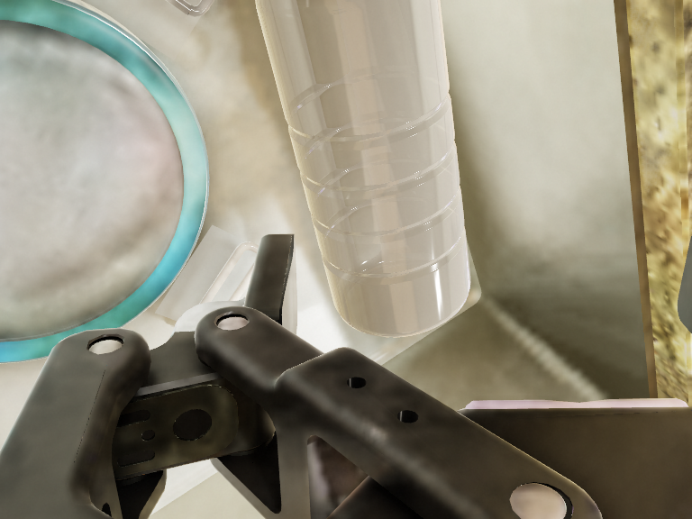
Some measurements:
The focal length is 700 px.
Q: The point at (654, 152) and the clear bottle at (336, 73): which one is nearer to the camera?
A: Should be the point at (654, 152).
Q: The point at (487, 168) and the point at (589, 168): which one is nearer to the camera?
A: Should be the point at (589, 168).
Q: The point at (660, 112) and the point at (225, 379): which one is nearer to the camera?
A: Should be the point at (225, 379).
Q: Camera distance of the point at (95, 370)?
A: Around 97 mm.
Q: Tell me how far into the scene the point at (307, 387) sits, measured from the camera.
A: It's roughly 86 mm from the lens.
